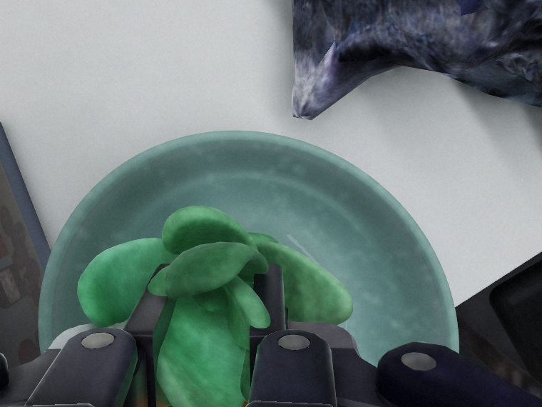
Taking depth into account, the surface at [518, 291] and the surface at [89, 39] are 25 inches apart.
Weighing the surface at [518, 291] against the surface at [428, 387] for camera distance, the nearer is the surface at [428, 387].
Comparing how far the surface at [79, 34] and the surface at [315, 400] are from the camera, the nearer is the surface at [315, 400].
